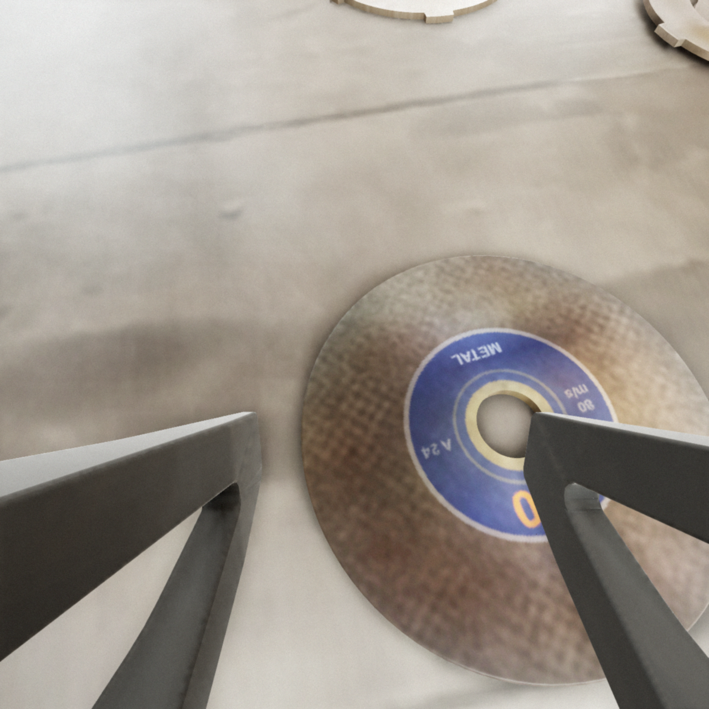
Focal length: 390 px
The camera sees point (196, 446) at a depth of 0.05 m.
Of point (10, 323) and point (235, 117), the one with the larger depth is point (235, 117).
The z-distance from the camera to point (98, 22) is 0.17 m.
The vector from point (235, 117) to point (10, 323) has a length of 0.10 m.
Straight-line distance, point (162, 50) to point (654, 199): 0.19 m.
